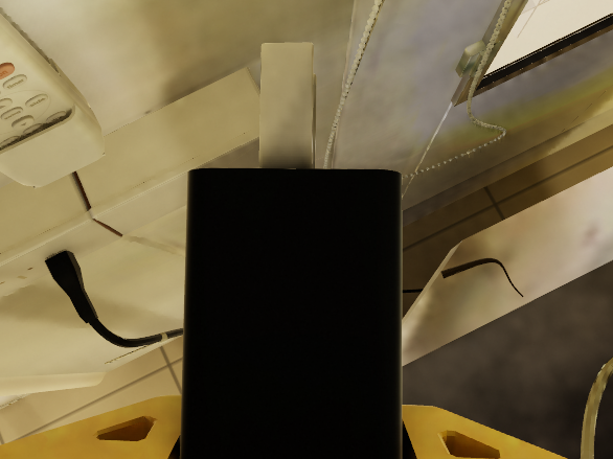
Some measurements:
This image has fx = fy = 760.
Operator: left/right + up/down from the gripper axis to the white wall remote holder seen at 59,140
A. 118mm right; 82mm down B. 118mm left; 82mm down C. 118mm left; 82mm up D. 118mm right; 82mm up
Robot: B
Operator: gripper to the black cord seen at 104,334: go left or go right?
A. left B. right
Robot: A
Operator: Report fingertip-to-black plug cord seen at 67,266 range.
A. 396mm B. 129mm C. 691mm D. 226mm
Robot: A
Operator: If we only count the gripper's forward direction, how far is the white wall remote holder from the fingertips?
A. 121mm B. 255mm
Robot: B
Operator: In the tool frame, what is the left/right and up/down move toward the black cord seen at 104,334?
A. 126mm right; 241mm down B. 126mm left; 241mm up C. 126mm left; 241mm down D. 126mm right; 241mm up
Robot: C
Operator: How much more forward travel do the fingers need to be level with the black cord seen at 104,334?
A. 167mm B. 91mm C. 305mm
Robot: C
